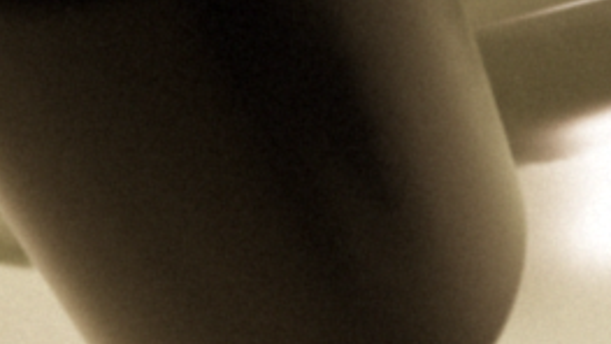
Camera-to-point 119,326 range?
around 317 mm

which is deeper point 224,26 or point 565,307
point 565,307

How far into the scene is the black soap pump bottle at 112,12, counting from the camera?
around 254 mm

